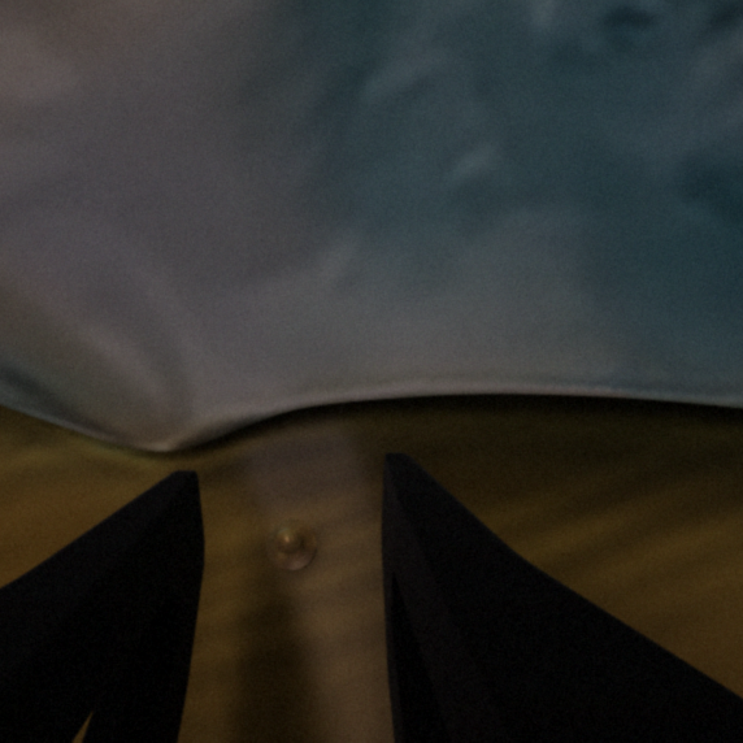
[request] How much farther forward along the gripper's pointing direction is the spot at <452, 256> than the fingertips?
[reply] 39 mm
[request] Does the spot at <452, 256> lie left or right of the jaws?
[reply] right
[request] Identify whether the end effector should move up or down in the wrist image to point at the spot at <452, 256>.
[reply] up
